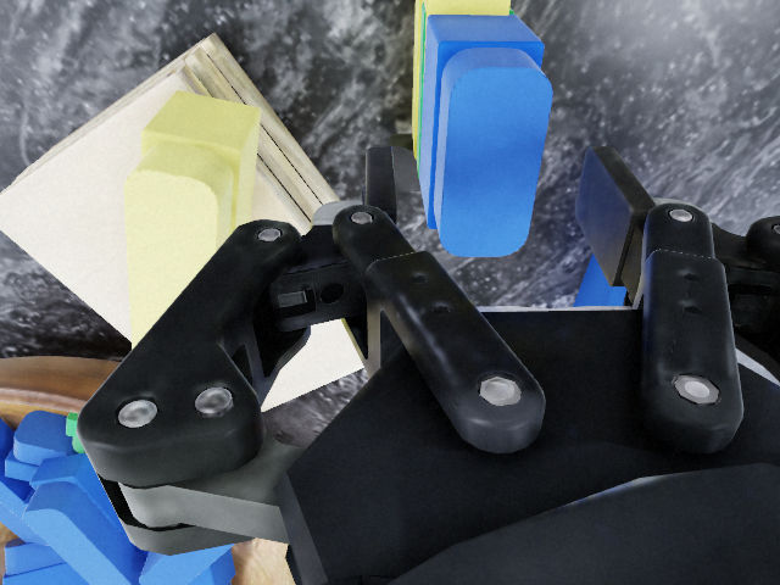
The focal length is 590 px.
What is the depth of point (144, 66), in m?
0.269
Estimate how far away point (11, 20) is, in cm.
25.7
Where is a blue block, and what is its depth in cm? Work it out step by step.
Pixel: (484, 199)
Edges: (480, 256), (491, 14)
Size in the image = √((491 - 480)² + (256 - 14)²) = 242 px
Real size ≈ 8.0 cm
Distance from the camera = focal length · real size / size in the image = 590 · 8.0 / 242 = 19.5 cm
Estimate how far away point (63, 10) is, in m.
0.255
